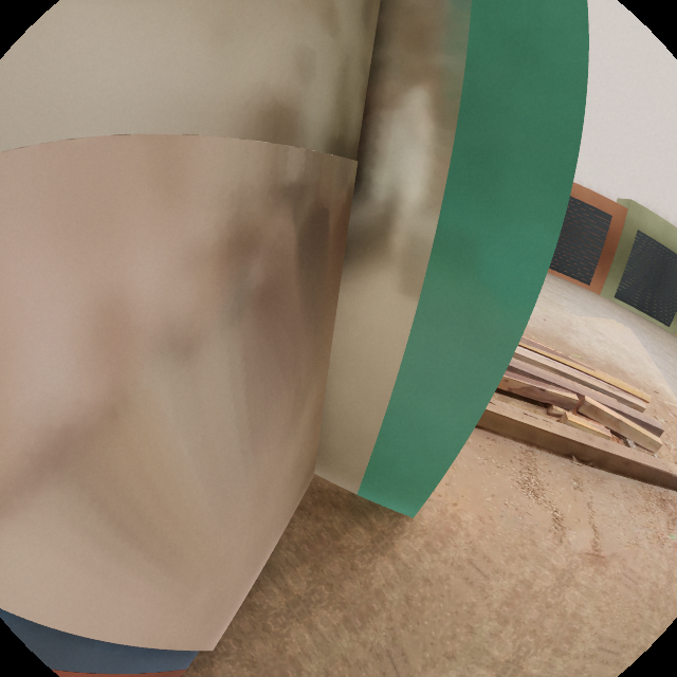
By my estimate, the surface at [528, 419] is 111.8 centimetres from the camera.
The distance between the camera and the surface at [614, 468] comes out to 97.2 centimetres.
By my estimate, the surface at [527, 420] is 111.2 centimetres from the camera.
The depth of the surface at [498, 417] is 113.8 centimetres.
